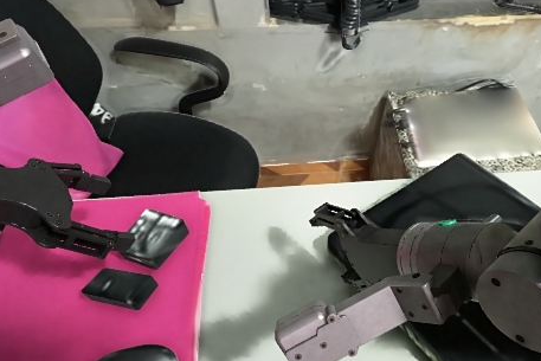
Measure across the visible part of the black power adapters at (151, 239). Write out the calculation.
True size: about 7.5 cm
Edges: (132, 262), (172, 215)
Size in pixels = sqrt((172 - 132)^2 + (262 - 215)^2) = 62 px
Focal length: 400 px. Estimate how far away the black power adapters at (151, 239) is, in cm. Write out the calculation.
Distance = focal length * true size / size in pixels = 400 * 7.5 / 62 = 48.4 cm
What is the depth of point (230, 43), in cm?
107.0
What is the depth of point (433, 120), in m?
1.141
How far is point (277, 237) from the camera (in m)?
0.538
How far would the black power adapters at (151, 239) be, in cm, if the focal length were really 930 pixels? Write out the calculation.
Distance = focal length * true size / size in pixels = 930 * 7.5 / 62 = 112.5 cm
